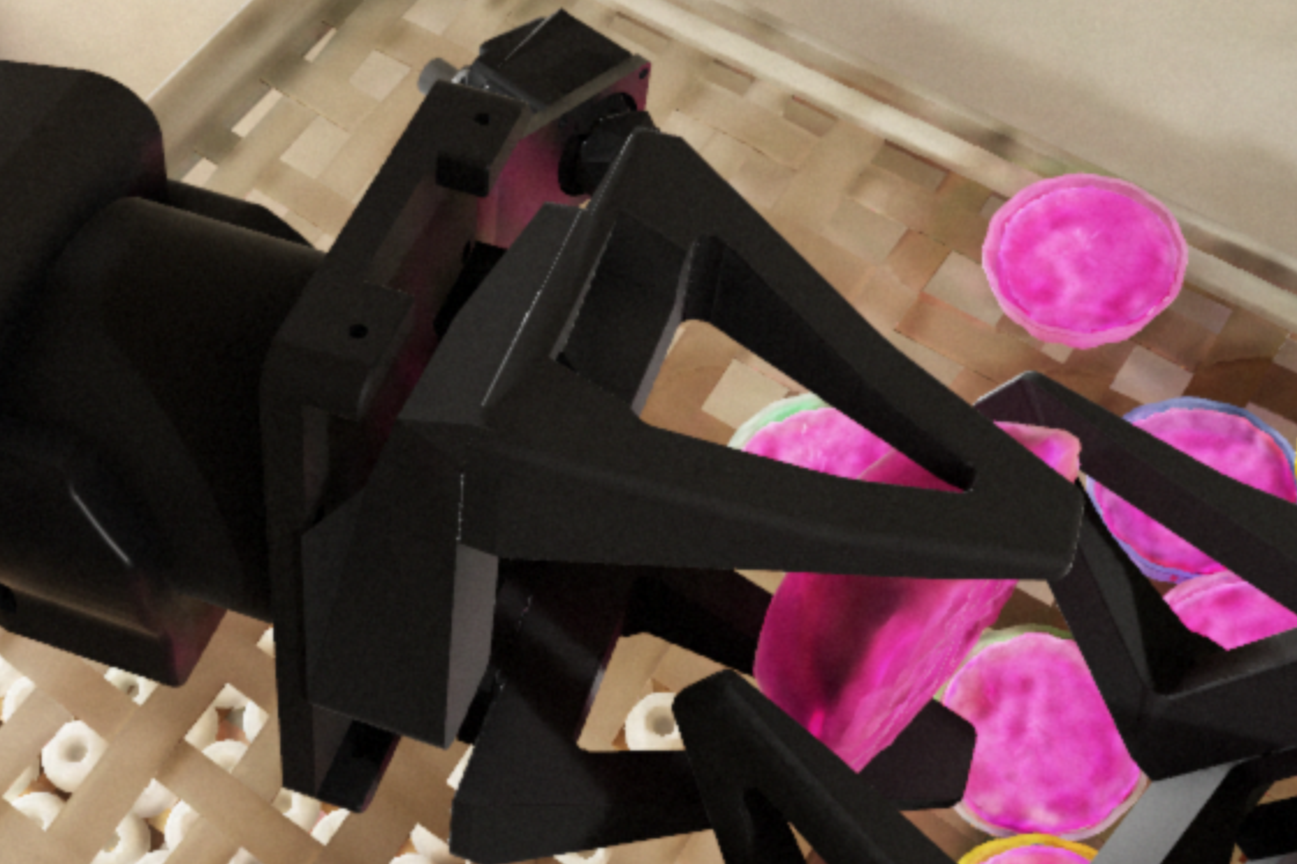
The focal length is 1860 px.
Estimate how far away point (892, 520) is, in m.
0.24
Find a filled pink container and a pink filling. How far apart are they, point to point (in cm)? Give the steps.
Filled pink container: pixel (1170, 225), depth ≈ 62.2 cm
Pink filling: pixel (1103, 281), depth ≈ 61.5 cm
Offset in the image plane ≈ 3.2 cm
Depth offset = 62.2 - 61.5 = 0.7 cm
Total distance = sqrt(offset in the image plane^2 + depth offset^2) = sqrt(3.2^2 + 0.7^2) = 3.3 cm
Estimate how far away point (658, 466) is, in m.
0.23
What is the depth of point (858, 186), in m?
0.68
